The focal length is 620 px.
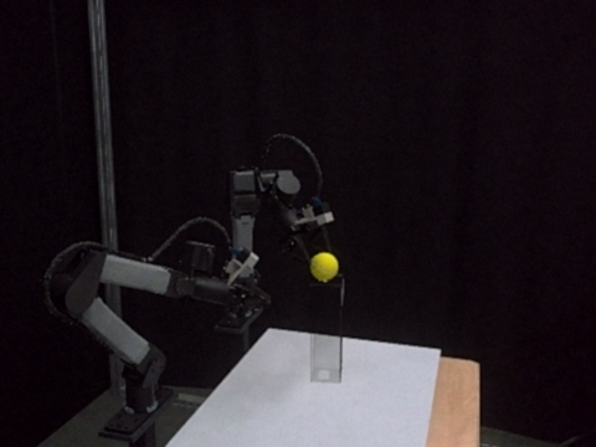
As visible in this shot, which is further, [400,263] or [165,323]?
[165,323]

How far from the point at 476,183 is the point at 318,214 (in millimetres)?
1149

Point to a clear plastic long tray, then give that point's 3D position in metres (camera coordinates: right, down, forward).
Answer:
(332, 317), at (0.081, 0.225, 1.493)

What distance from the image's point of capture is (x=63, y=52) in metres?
2.434

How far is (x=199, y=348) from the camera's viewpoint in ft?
9.422

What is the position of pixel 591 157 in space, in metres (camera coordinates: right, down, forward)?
(1.036, -0.235, 2.257)

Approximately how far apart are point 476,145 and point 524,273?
53.3cm

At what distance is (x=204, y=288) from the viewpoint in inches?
55.60

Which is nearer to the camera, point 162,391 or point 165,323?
point 162,391

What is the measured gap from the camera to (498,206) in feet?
7.929

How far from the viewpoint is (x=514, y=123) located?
2.324 meters

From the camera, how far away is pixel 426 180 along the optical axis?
2.504 meters

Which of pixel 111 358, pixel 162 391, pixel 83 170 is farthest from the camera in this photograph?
pixel 111 358

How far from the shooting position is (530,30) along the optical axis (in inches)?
87.35

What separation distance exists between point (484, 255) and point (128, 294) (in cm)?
158.1

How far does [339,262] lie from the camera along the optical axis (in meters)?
2.708

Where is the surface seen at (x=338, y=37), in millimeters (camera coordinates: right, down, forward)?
(154, -715, 2397)

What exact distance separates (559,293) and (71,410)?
2.047 meters
